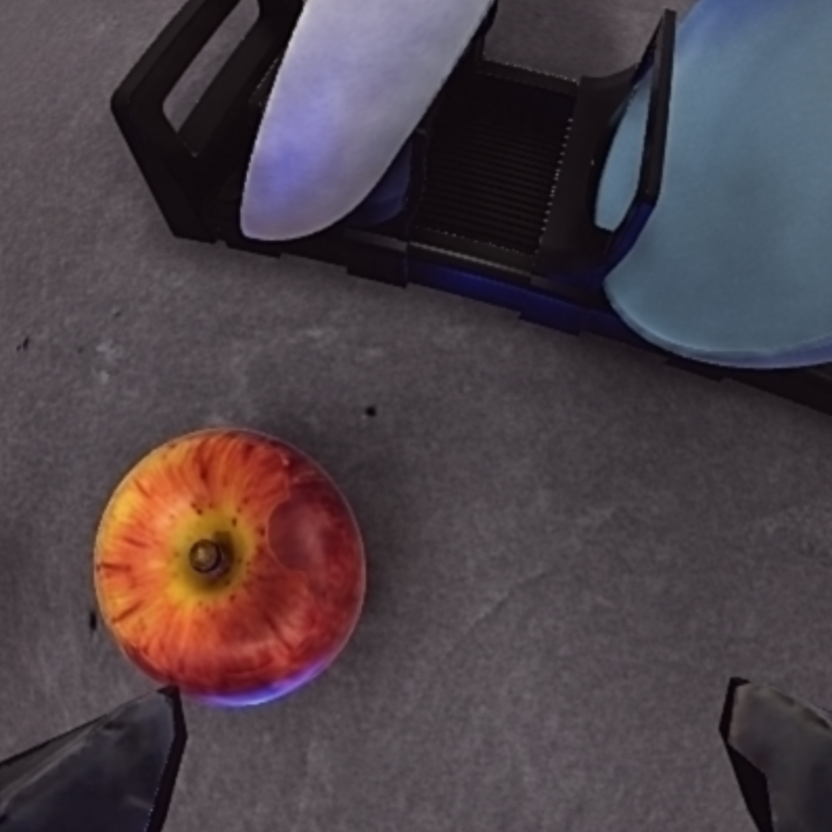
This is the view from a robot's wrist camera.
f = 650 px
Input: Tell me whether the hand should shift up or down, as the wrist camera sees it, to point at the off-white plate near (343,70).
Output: up
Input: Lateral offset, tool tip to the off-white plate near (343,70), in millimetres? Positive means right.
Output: -19
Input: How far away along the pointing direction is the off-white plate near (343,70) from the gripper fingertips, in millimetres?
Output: 23
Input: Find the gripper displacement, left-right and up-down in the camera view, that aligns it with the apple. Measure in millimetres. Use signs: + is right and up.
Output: [-45, 16]
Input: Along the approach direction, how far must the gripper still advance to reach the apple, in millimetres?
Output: 57
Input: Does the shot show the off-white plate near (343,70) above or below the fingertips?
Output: above
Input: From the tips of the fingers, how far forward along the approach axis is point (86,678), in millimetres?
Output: 92
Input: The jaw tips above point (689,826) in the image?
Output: yes
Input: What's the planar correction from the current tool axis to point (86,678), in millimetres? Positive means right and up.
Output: [-119, -52]
